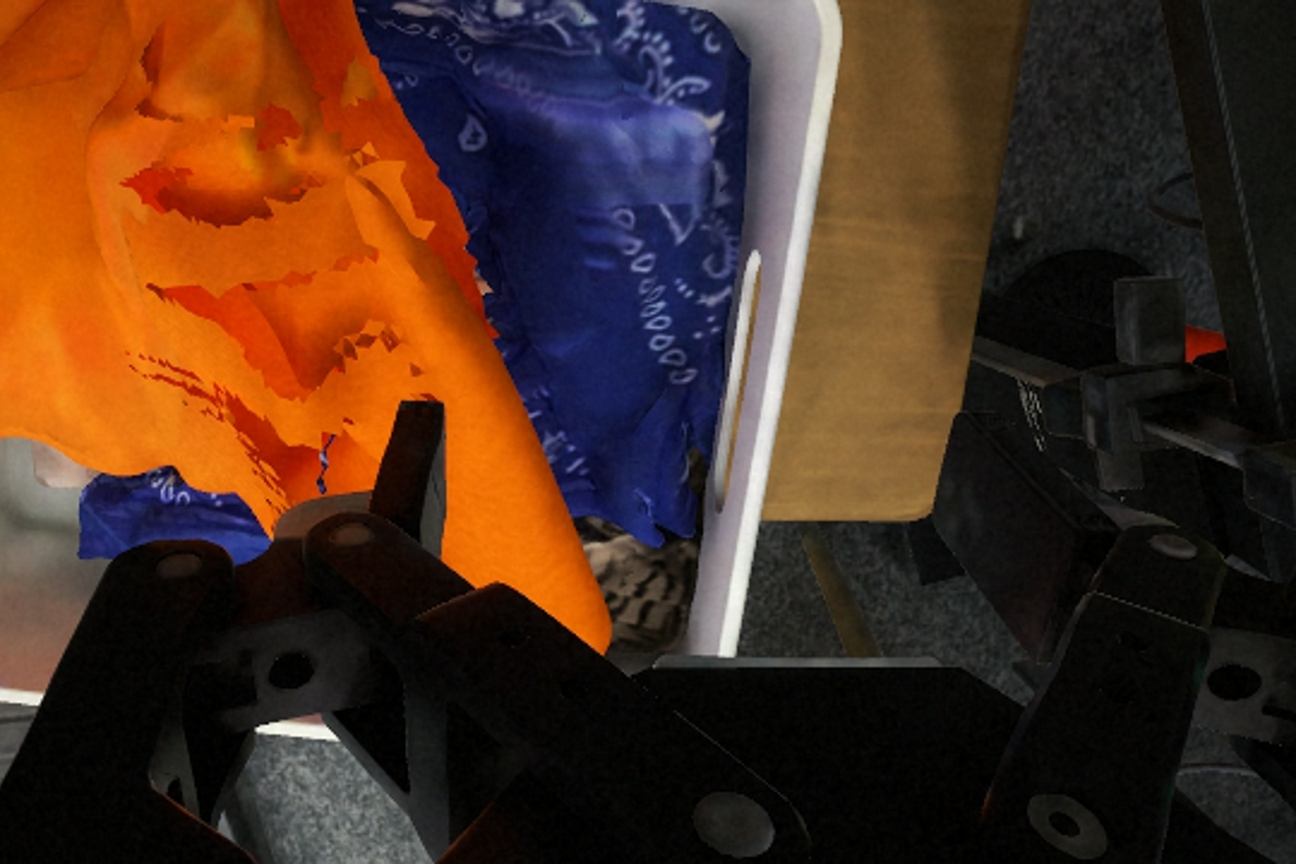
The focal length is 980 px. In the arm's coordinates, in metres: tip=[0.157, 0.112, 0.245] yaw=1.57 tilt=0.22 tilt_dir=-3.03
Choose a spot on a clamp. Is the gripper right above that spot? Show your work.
Clamp: at (1119, 409)
Where the gripper would land: (609, 291)
Error right in the image ≈ 0.199 m
Error up in the image ≈ -0.041 m
Image right, in the arm's axes = (cos(yaw), sin(yaw)) = (cos(1.57), sin(1.57)) = (0.001, 1.000)
Image up, in the arm's axes = (-sin(yaw), cos(yaw)) = (-1.000, 0.001)
Move = error right · image right + error up · image up = 0.199 · (0.001, 1.000) + (-0.041) · (-1.000, 0.001) = (0.041, 0.199) m
Target = tip + move = (0.157, 0.112) + (0.041, 0.199) = (0.198, 0.311) m
Distance to move = √(0.041² + 0.199²) = 0.203 m
Lined up (within 0.02 m)? 0.203 ≥ 0.02, so no
